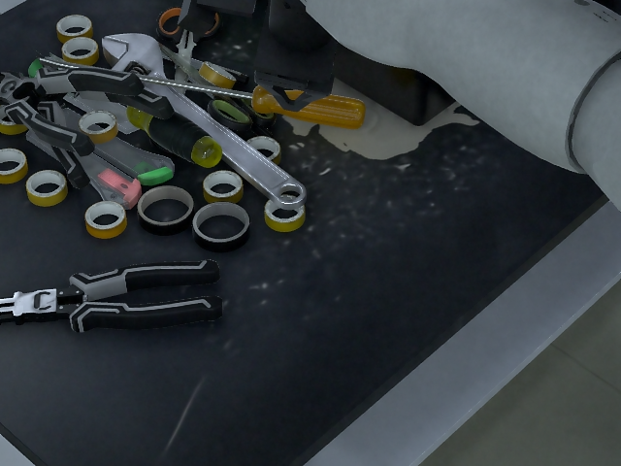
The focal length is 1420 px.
1. Find the depth of the green handled scissors at pixel 249,114. [metres]
1.32 m
2. Distance, the point at 205,178 to the green handled scissors at pixel 249,114? [metres]
0.09 m
3. What's the distance from my viewpoint to the small tape roll at pixel 86,60? [metres]
1.39 m
